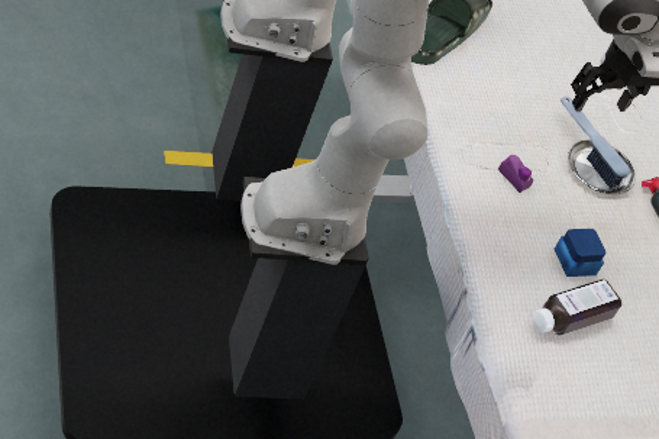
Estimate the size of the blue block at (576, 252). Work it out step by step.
Actual size ≈ 9.2 cm
Opposite edges: (556, 252), (606, 252)
Size in pixels = 606 - 556 = 50 px
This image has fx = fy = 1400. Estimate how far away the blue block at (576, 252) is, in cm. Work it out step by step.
Distance = focal length × actual size / size in pixels = 1400 × 9.2 / 50 = 257.6 cm
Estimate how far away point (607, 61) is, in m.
2.395
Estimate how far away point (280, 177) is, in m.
2.394
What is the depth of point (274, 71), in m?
2.777
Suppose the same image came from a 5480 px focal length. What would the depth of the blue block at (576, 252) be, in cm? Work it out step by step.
Distance = focal length × actual size / size in pixels = 5480 × 9.2 / 50 = 1008.3 cm
